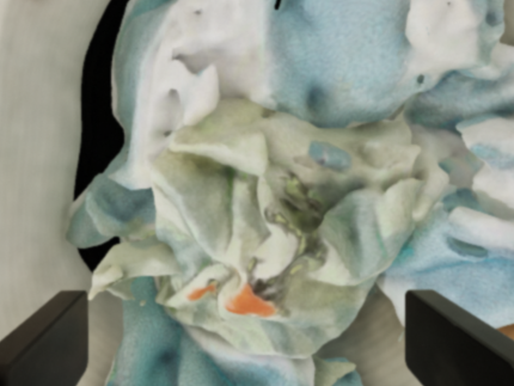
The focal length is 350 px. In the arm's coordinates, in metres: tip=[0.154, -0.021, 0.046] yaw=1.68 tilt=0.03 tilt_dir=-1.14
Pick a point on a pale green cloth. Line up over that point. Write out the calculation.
Pale green cloth: pixel (288, 204)
Spot straight below the gripper: (239, 248)
Offset right in the image ≈ 0.032 m
Offset up in the image ≈ 0.018 m
Image right, in the arm's axes = (cos(yaw), sin(yaw)) = (cos(1.68), sin(1.68)) = (-0.109, 0.994)
Image up, in the arm's axes = (-sin(yaw), cos(yaw)) = (-0.994, -0.109)
Move = offset right * image right + offset up * image up = 0.032 * (-0.109, 0.994) + 0.018 * (-0.994, -0.109) = (-0.021, 0.030) m
Goal = tip + move = (0.154, -0.021) + (-0.021, 0.030) = (0.133, 0.009) m
Distance to move = sqrt((-0.021)^2 + 0.030^2) = 0.037 m
Lined up to begin with (within 0.02 m)? 0.037 >= 0.02, so no
